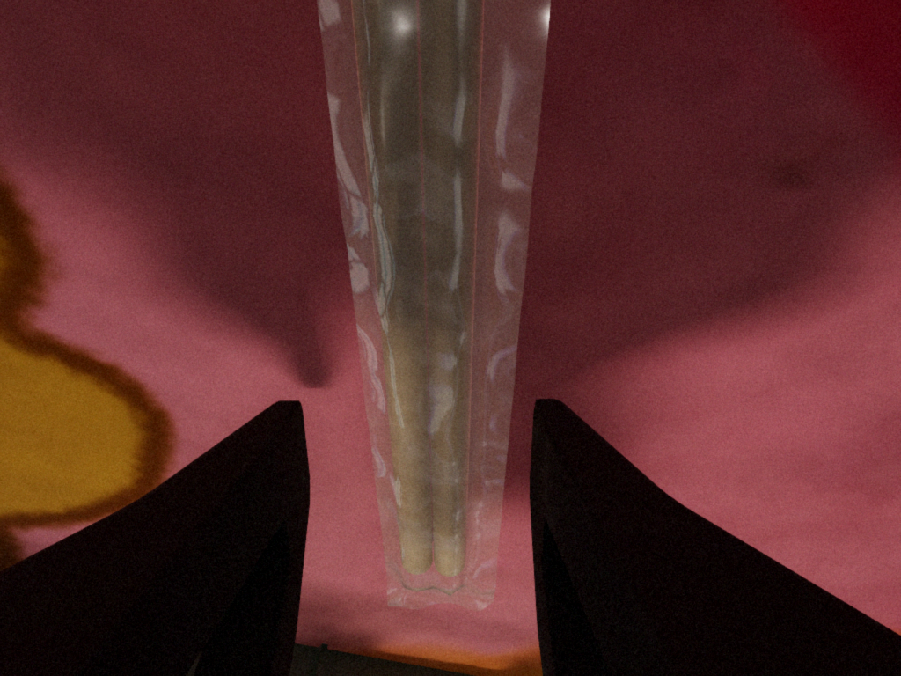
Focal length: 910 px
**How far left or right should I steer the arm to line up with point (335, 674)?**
The side offset from the fingertips to point (335, 674) works out to 2.0 cm to the left.

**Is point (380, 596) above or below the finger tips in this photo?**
In the photo, point (380, 596) is below the finger tips.

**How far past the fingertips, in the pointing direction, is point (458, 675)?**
Point (458, 675) lies ahead of the gripper tips, along the gripper axis, by 4.2 cm.

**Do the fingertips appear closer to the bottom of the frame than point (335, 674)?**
No.

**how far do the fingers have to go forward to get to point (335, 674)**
The approach-axis offset between the TCP and point (335, 674) is 3.6 cm.

